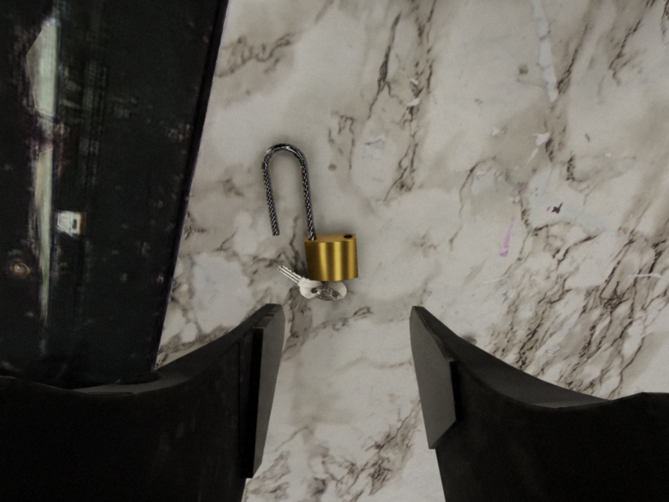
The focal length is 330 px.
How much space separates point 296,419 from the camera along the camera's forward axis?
0.27 metres

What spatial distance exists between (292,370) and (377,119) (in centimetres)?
17.9

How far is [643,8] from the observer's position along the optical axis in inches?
6.53

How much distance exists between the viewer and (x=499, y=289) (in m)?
0.23

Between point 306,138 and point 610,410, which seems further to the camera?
point 306,138

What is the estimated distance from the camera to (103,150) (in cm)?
17.3

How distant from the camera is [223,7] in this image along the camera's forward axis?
15.5cm

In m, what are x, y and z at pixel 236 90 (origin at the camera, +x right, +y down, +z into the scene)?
(-0.049, -0.081, 0.168)

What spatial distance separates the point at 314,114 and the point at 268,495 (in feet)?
1.06

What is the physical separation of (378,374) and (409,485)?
0.471ft

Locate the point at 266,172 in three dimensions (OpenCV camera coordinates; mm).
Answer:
(-36, -42, 179)

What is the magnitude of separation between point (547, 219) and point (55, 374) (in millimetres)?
340

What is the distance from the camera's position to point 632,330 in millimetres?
252

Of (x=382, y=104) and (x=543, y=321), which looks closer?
(x=382, y=104)

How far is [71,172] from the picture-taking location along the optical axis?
0.579 feet

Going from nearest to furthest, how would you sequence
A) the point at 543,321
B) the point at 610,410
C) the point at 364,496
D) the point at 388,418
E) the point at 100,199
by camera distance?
1. the point at 610,410
2. the point at 100,199
3. the point at 543,321
4. the point at 388,418
5. the point at 364,496

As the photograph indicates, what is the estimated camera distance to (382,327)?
0.769ft
